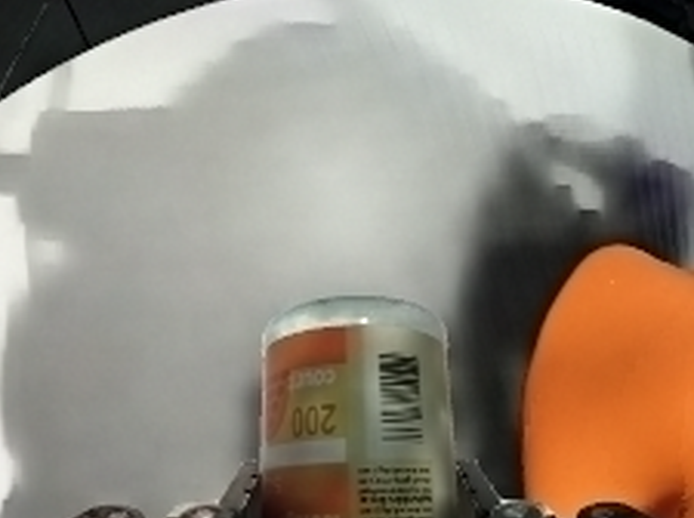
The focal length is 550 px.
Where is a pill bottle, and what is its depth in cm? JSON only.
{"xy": [399, 513], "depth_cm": 11.7}
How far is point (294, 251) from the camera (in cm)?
20.1
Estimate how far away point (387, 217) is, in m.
0.21
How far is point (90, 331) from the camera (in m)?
0.18
